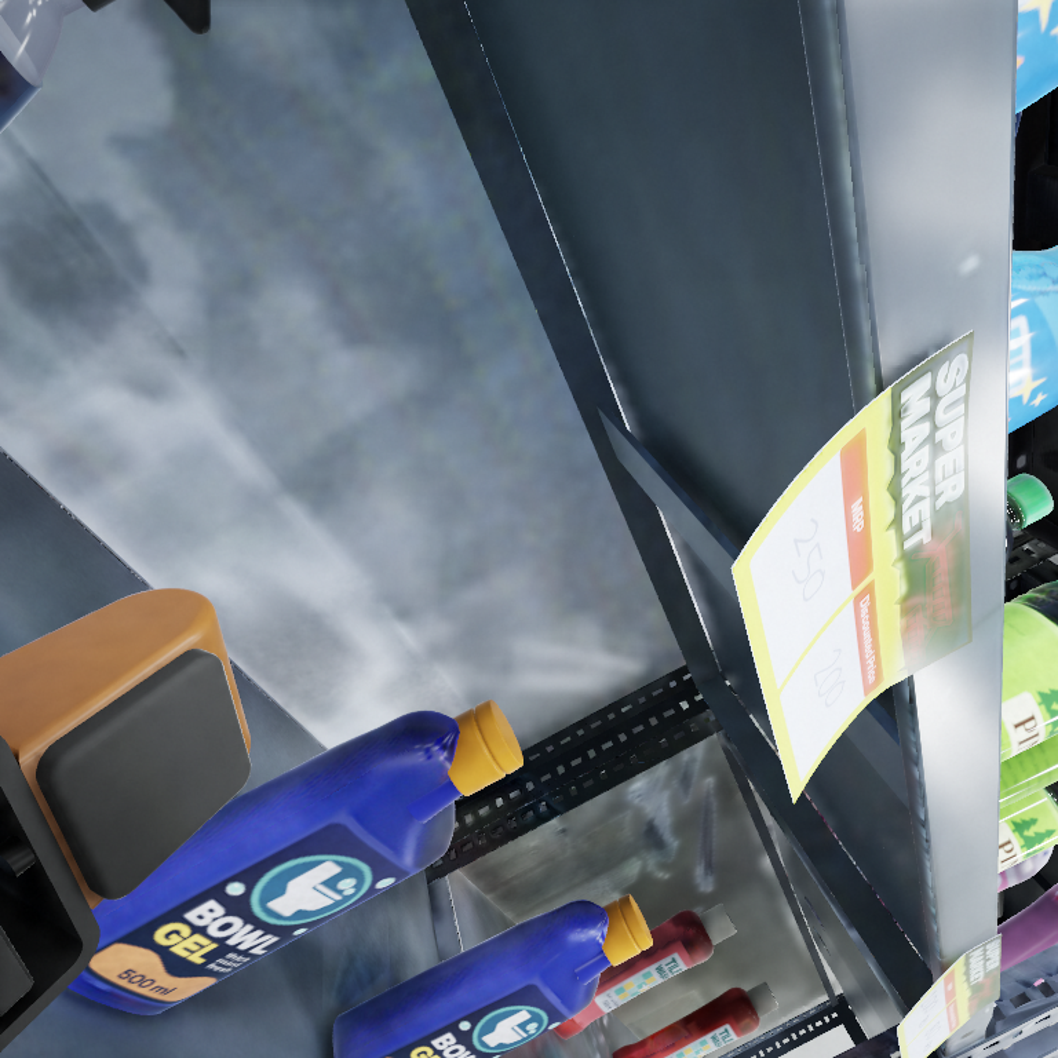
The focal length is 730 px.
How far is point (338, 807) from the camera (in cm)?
31.2
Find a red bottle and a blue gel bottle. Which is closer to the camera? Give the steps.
Red bottle: pixel (718, 1020), depth ≈ 107.9 cm
Blue gel bottle: pixel (485, 1013), depth ≈ 46.9 cm
Depths: 46.9 < 107.9
Closer to the camera: blue gel bottle
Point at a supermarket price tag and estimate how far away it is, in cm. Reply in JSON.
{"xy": [896, 568], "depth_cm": 17.7}
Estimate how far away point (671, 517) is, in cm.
51.5
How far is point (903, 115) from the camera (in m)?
0.12
